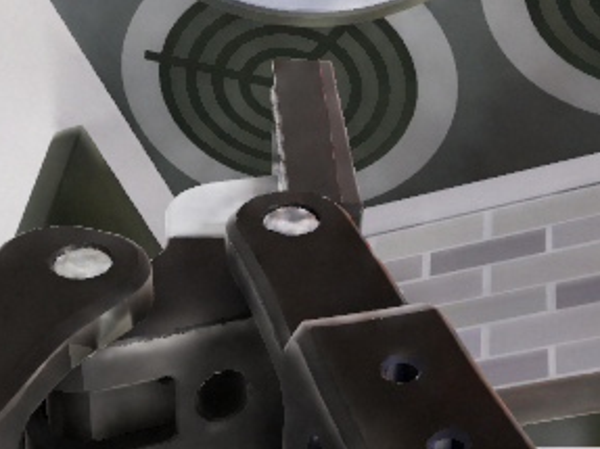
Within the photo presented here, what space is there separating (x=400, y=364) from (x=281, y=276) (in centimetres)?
2.0

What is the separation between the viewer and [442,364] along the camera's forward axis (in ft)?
0.321

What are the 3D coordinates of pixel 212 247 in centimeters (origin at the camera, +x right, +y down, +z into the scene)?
(-0.8, 0.2, 13.2)

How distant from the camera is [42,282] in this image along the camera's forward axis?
11.5cm

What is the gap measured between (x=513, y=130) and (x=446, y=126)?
0.023 meters

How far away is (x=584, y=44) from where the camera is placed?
47.5cm

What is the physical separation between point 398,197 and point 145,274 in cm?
41.5

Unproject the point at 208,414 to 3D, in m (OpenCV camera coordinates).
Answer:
(-0.008, 0.017, 0.125)

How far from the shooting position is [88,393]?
12.0 centimetres

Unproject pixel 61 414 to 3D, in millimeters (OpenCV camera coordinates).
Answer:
(-20, 16, 122)

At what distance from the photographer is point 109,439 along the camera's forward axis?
4.85 inches

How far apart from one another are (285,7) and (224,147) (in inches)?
4.86

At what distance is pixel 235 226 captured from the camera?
0.123m

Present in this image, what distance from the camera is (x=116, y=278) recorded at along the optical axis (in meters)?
0.116

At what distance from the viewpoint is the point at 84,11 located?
0.487 m

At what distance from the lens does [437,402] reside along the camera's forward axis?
9.4 centimetres
